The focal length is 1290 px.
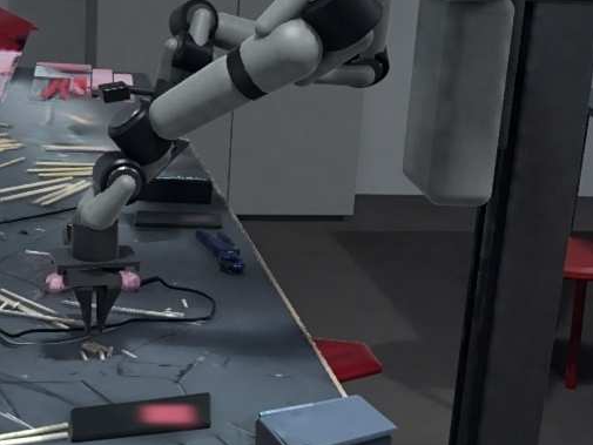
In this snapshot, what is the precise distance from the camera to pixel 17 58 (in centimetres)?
328.6

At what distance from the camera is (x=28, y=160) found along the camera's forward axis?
2.570 metres

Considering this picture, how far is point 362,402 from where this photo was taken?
140.8 centimetres

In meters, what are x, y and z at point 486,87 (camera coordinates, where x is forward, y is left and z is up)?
(1.734, -0.255, 0.181)

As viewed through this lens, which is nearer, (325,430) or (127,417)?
(325,430)

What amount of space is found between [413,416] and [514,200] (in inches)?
62.71

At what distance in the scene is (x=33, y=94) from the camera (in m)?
3.147

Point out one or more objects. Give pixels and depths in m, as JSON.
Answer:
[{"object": "blue-grey box", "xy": [294, 438], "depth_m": 1.330}]

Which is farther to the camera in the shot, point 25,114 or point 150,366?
point 25,114

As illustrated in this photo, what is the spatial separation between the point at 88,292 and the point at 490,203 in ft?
2.052

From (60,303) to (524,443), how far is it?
729 millimetres

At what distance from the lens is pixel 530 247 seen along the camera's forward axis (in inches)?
72.91

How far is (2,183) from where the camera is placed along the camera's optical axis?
7.834 feet

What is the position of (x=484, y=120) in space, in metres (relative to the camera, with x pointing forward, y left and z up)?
(1.747, -0.254, 0.138)

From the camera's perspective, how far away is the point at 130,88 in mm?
2006

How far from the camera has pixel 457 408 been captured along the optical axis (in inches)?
78.51

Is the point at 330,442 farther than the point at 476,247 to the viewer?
No

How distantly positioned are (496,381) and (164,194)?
0.749 metres
